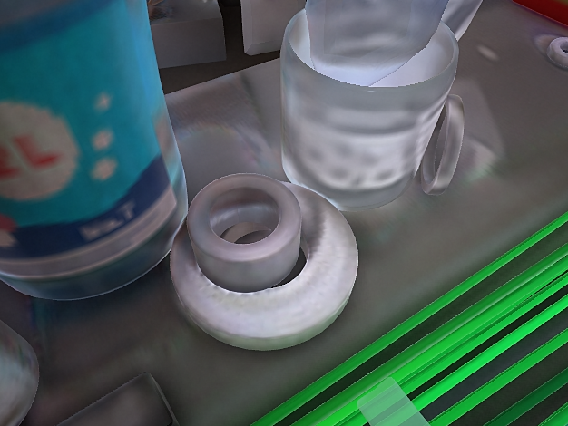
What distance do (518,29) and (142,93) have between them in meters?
0.381

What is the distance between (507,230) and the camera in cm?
26.0

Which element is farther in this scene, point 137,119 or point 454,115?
point 454,115

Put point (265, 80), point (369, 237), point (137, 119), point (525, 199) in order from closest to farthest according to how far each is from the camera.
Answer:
point (137, 119)
point (369, 237)
point (525, 199)
point (265, 80)

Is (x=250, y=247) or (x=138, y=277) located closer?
(x=250, y=247)

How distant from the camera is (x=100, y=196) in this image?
17.5 centimetres

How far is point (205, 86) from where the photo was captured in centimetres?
34.3

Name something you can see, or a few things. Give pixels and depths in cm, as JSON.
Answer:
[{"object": "small tape roll", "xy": [269, 201], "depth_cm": 21.8}, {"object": "white ring", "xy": [329, 243], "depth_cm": 23.2}]

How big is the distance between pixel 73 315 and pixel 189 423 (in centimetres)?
8.5

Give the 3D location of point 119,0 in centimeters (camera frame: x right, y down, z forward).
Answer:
(-5.3, -6.8, 13.9)

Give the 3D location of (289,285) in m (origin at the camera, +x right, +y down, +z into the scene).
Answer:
(0.003, 0.037, 0.216)

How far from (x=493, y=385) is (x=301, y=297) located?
9.4cm

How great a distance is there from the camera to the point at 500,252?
25.0 cm

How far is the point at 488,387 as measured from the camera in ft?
0.615

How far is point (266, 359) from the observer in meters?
0.209

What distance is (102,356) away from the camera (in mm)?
209

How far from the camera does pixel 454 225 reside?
0.262 meters

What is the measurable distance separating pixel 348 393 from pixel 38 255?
0.144 m
